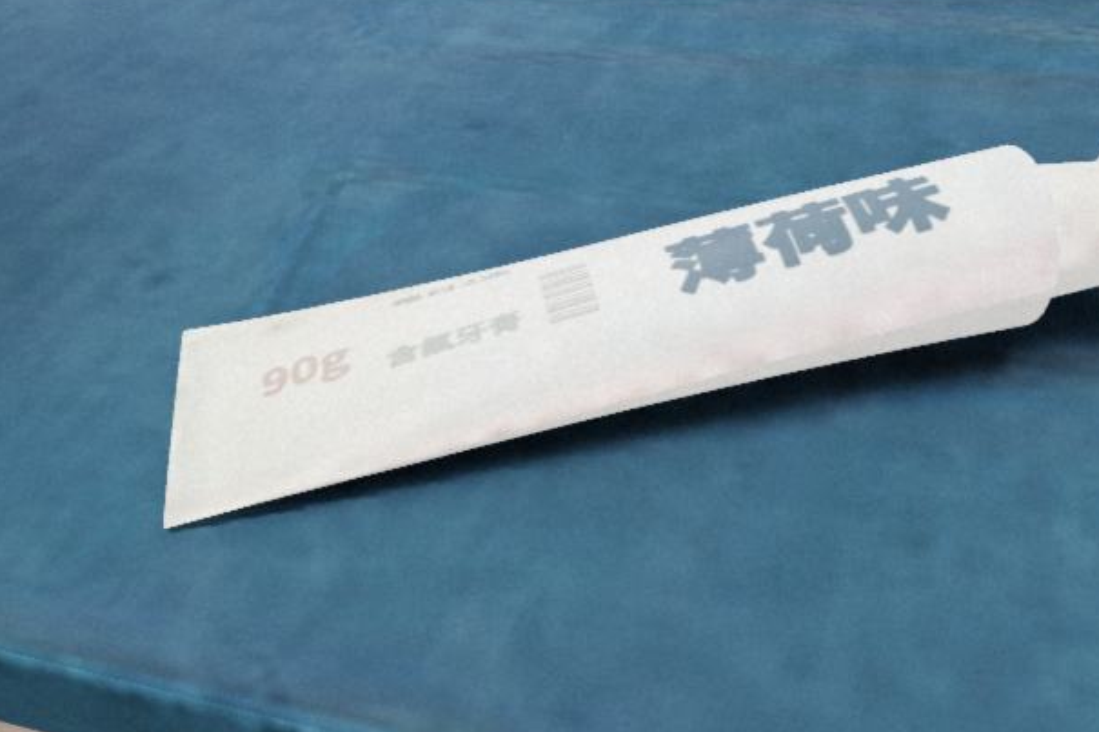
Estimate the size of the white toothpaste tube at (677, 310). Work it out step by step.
Physical span ≈ 15.8 cm
Endpoints: (172, 430), (1058, 220)
Span in the image = sqrt((1058 - 172)^2 + (430 - 220)^2) = 911 px
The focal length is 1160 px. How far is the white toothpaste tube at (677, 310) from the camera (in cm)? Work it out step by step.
Depth = focal length * physical span / span in the image = 1160 * 15.8 / 911 = 20.1 cm
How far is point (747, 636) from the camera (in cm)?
17.1
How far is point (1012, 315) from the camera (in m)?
0.21
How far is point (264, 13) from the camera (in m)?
0.34
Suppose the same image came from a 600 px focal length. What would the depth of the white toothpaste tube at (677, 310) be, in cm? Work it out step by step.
Depth = focal length * physical span / span in the image = 600 * 15.8 / 911 = 10.4 cm
